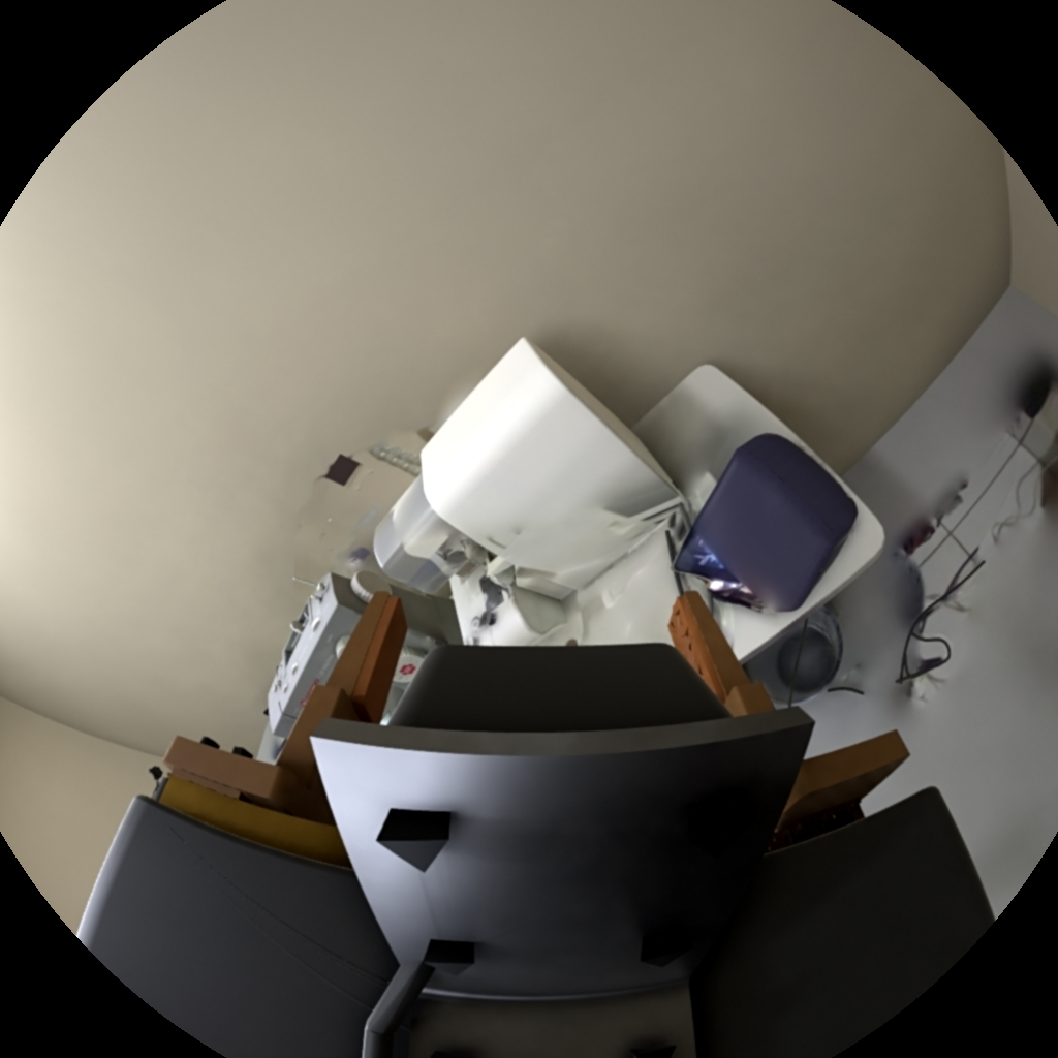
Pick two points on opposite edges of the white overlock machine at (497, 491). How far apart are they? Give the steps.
Physical span ≈ 29.8 cm
Endpoints: (435, 434), (592, 578)
Span in the image = √((592 − 435)² + (578 − 434)²) = 213 px
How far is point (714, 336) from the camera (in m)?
0.60
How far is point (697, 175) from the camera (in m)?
0.40
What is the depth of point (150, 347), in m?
0.37
